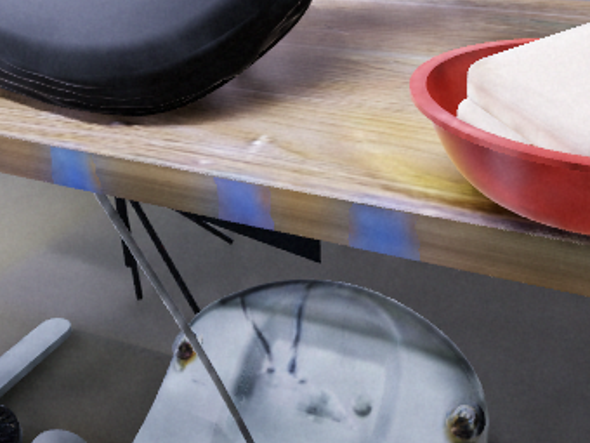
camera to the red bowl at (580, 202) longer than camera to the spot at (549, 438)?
no
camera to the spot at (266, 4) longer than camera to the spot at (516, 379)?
no
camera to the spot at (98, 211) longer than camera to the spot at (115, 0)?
yes
